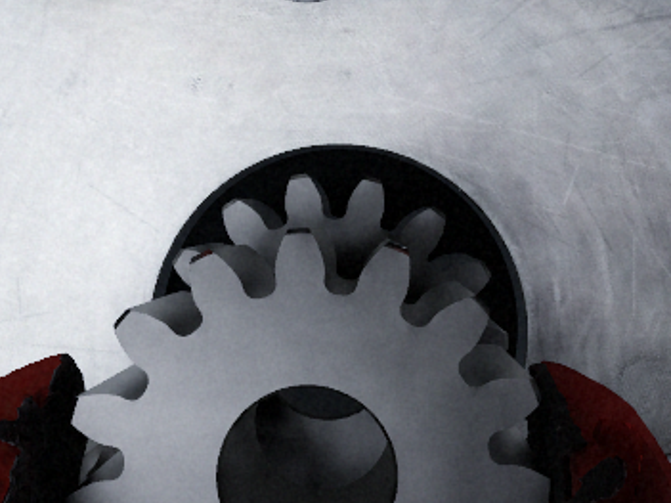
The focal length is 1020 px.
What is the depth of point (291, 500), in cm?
10.5
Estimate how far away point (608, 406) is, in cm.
9.3
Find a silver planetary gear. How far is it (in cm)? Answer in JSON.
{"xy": [438, 437], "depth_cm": 8.7}
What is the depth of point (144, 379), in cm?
9.7
